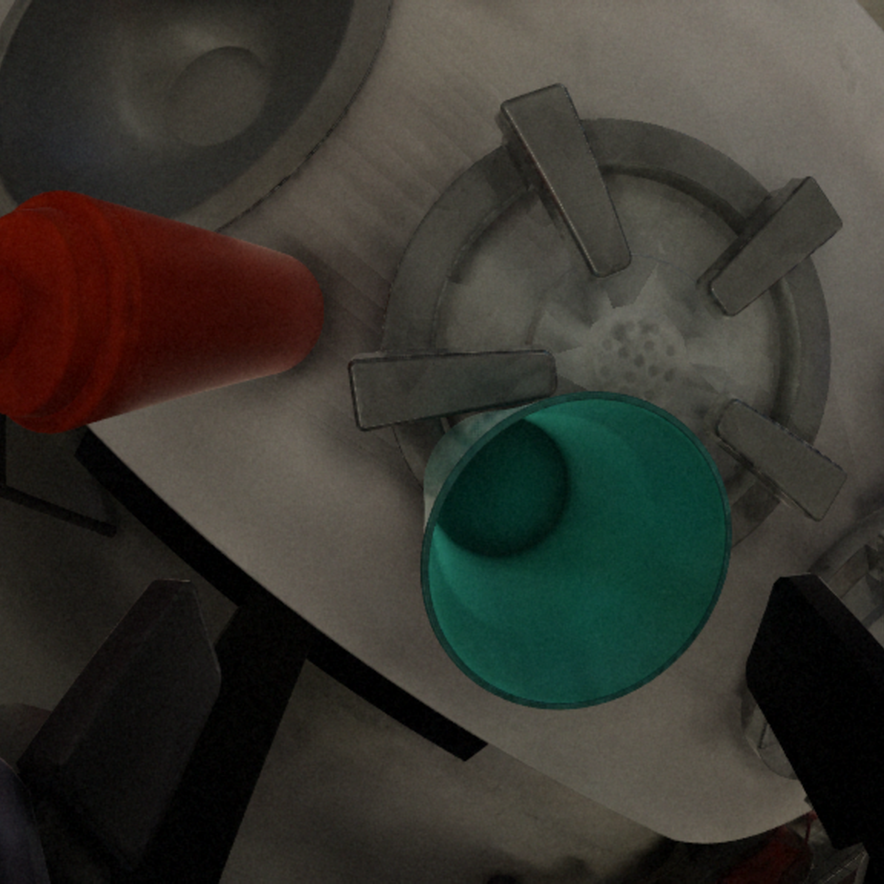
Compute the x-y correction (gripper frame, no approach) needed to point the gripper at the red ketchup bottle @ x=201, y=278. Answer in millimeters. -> left by 46, up by 51
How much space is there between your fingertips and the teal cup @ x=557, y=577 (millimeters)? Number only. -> 38
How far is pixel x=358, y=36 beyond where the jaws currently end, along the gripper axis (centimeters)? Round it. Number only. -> 8
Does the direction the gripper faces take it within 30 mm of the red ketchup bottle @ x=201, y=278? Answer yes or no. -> No.
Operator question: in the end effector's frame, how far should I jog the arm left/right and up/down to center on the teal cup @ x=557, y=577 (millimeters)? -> right by 17, down by 17
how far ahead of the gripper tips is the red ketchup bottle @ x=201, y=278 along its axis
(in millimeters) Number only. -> 10
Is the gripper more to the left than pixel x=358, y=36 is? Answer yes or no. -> No.
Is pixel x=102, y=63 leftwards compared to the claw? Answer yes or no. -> Yes.
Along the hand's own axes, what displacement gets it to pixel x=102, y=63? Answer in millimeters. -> left by 156, up by 151, forward by 132
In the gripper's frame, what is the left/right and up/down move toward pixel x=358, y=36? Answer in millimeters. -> left by 33, up by 119
